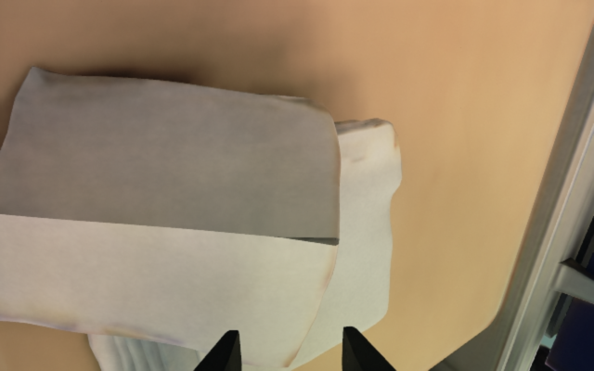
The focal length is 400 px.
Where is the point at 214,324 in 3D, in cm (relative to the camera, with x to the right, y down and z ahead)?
(-3.9, 6.7, 19.2)

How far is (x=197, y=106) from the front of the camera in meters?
0.188

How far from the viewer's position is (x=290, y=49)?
0.262m

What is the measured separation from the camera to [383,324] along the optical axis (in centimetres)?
47.8

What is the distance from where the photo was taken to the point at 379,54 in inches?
12.20

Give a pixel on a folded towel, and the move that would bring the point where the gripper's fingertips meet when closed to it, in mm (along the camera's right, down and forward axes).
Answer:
[169, 252], offset (-54, -14, 68)

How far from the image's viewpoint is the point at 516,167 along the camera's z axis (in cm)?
53.2

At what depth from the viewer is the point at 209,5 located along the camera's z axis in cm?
22.1

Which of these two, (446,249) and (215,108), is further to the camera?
(446,249)

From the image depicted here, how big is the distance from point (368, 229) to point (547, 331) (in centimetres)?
69.3

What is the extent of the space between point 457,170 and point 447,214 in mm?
57

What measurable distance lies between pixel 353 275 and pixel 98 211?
0.169 metres

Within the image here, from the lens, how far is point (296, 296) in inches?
7.11

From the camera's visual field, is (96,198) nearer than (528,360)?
Yes

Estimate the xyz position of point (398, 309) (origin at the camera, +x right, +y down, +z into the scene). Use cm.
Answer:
(12.4, 15.1, 48.6)

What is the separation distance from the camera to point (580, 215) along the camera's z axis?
585mm

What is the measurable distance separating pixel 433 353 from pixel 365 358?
0.600m

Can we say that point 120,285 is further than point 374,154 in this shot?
No
